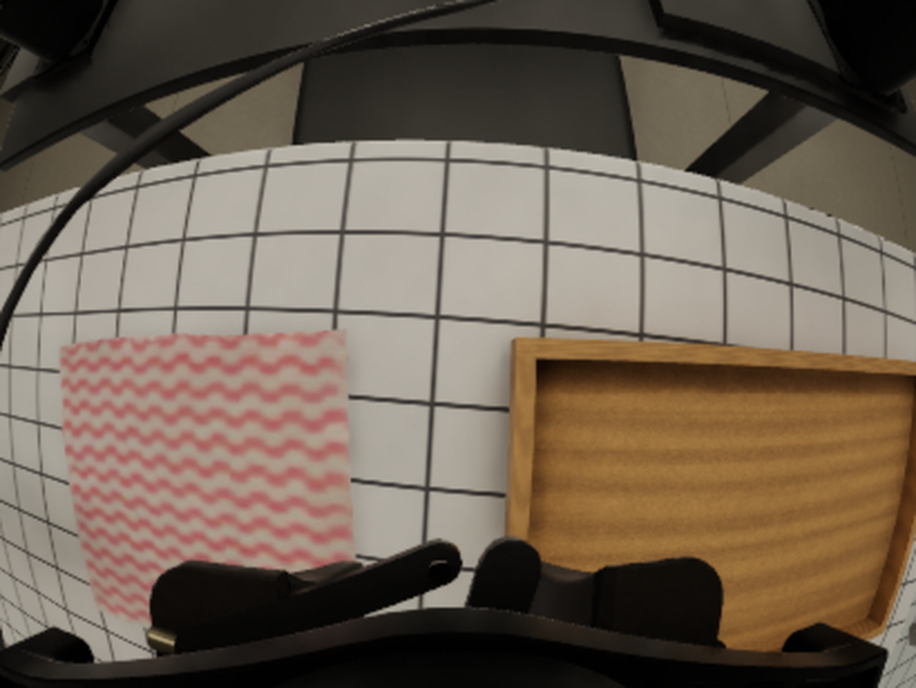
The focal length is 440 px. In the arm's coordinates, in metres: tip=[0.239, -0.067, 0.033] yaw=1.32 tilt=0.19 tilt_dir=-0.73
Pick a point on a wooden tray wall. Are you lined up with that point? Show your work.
Wooden tray wall: pixel (903, 532)
Going straight down, the gripper lands at: (451, 513)
Error right in the picture: about 0.307 m
Error up in the picture: about -0.036 m
Picture right, in the arm's axes = (cos(yaw), sin(yaw)) = (cos(1.32), sin(1.32)) = (0.248, 0.969)
Picture up, in the arm's axes = (-sin(yaw), cos(yaw)) = (-0.969, 0.248)
Move = error right * picture right + error up * picture up = 0.307 * (0.248, 0.969) + (-0.036) * (-0.969, 0.248) = (0.111, 0.289) m
New position = tip + move = (0.239, -0.067) + (0.111, 0.289) = (0.350, 0.222) m
Distance to move = sqrt(0.111^2 + 0.289^2) = 0.310 m
Lined up (within 0.02 m)? 0.310 >= 0.02, so no
